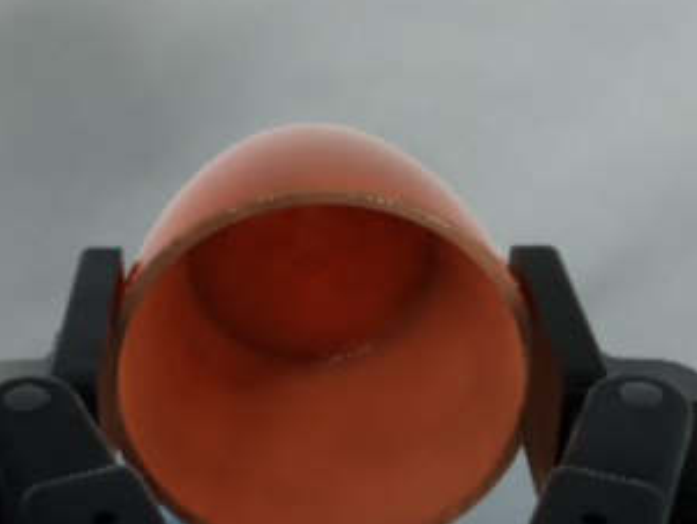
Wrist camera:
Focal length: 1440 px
**The orange cup located at 260,381 — depth, in inches?**
9.2

**What's the distance from my viewpoint to the point at 79,393, in inches?**
6.7

**Find the distance between the point at 302,522 and the camera. (Unit: inches)**
8.3

**If you stretched a string from the point at 179,10 straight to the point at 79,393, how long would it be, in inches?**
6.2

